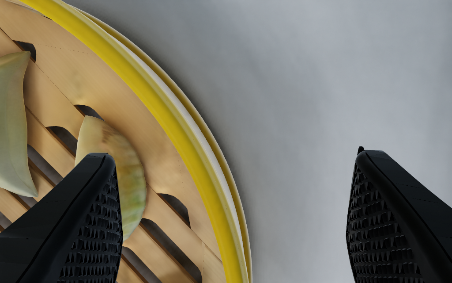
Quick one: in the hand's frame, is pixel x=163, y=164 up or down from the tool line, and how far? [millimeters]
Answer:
Down by 46 mm
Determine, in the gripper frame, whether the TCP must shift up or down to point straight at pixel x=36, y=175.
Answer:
Down
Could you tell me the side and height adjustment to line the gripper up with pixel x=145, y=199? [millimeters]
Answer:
Left by 33 mm and down by 57 mm
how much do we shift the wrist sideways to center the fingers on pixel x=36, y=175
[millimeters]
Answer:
Left by 76 mm
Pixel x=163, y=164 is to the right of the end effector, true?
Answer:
No
